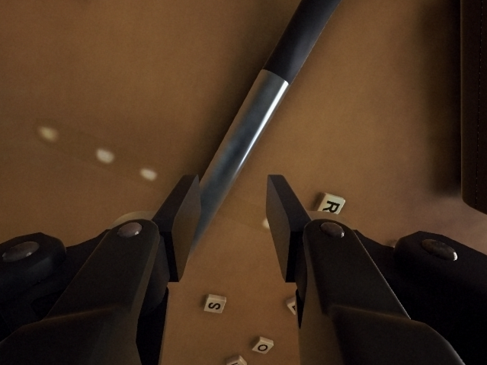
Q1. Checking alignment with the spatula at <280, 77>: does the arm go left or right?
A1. Right

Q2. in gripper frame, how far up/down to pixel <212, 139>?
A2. Up by 1.7 cm

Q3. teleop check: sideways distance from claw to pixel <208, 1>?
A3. Left by 1.5 cm

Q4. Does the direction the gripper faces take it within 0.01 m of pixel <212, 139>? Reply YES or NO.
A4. NO

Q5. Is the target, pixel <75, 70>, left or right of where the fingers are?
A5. Left

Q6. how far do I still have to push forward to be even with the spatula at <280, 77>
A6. Approx. 2.8 cm

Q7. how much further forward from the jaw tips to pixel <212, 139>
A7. Approx. 5.0 cm

